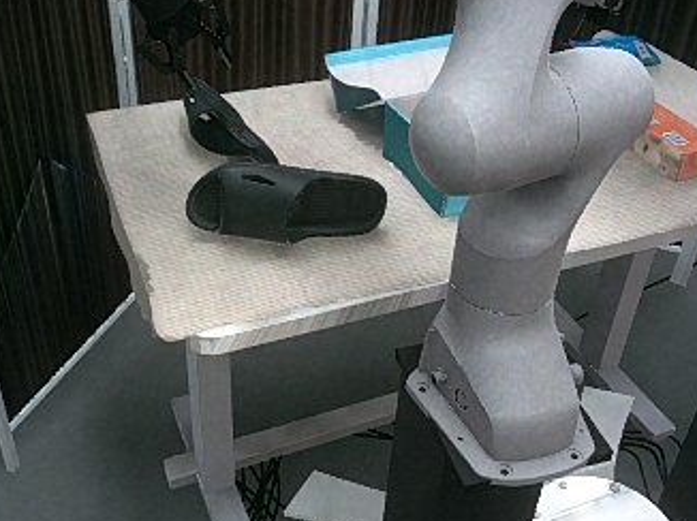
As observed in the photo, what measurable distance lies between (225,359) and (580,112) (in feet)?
2.954

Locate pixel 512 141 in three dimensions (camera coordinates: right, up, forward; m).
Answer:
(0.137, 0.099, 0.704)

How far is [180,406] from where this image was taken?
72.54 inches

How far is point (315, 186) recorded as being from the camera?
3.786 ft

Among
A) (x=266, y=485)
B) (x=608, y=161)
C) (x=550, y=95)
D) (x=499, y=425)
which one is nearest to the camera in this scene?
(x=550, y=95)

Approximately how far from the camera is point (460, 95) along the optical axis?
27.62 inches

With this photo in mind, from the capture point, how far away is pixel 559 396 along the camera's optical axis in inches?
34.05

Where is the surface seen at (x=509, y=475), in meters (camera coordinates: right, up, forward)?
(0.163, -0.216, 0.863)

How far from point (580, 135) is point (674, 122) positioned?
75.9 cm

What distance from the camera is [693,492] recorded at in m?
1.341

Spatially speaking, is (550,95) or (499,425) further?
(499,425)

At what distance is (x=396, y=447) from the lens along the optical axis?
1.110 m

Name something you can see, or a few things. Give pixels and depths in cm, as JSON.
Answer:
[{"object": "dark green slide", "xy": [266, 216], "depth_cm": 111.4}, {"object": "orange box", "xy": [685, 161], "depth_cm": 133.7}]

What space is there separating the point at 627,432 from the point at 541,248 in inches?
48.09

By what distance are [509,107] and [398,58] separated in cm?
86.9

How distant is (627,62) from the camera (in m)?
0.777

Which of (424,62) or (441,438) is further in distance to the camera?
(424,62)

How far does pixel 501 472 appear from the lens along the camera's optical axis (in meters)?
0.867
